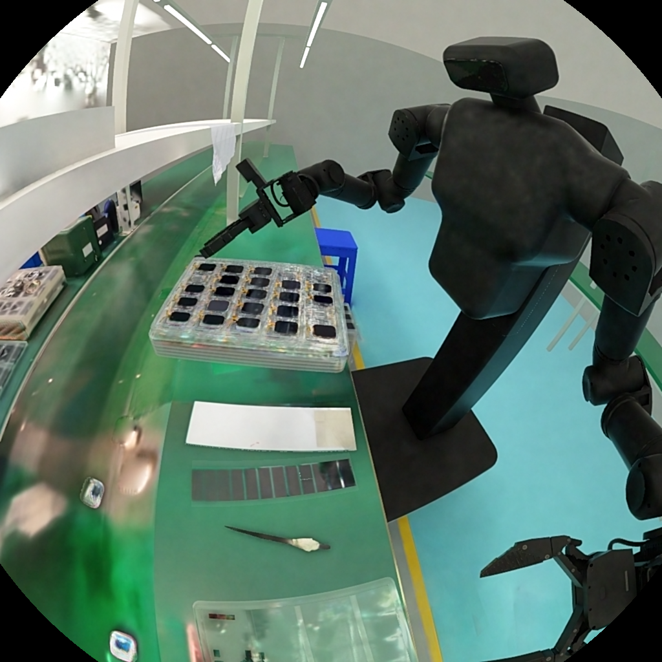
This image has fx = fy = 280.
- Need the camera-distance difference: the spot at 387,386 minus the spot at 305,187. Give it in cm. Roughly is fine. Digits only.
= 50
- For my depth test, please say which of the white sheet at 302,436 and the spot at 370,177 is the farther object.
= spot at 370,177
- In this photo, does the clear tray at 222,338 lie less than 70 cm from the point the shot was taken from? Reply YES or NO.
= YES
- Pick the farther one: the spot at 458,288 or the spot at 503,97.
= spot at 458,288
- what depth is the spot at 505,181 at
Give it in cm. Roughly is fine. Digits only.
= 28
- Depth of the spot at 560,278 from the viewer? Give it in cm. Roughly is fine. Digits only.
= 47
